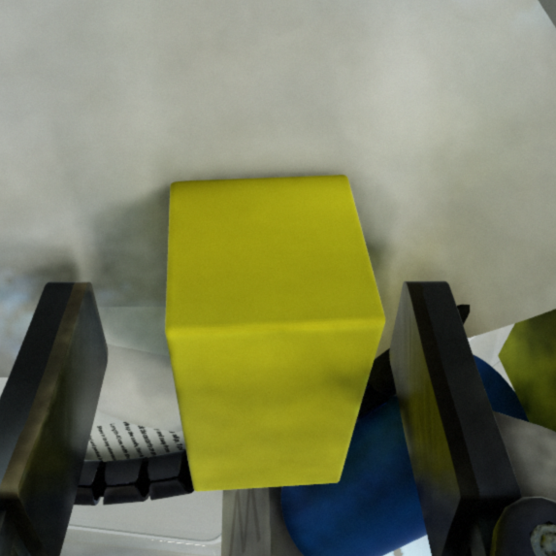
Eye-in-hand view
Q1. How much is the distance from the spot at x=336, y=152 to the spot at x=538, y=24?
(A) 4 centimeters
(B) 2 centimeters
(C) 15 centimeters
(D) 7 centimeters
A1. A

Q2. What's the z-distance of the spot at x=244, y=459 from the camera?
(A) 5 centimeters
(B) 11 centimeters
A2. B

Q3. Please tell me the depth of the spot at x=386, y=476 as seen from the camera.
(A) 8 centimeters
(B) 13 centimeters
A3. B

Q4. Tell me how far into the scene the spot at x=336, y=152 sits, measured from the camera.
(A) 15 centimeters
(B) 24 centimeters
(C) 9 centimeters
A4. C

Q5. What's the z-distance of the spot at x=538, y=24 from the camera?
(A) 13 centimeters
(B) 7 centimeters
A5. B

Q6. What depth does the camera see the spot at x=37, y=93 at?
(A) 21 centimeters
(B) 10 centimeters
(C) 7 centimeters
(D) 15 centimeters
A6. C

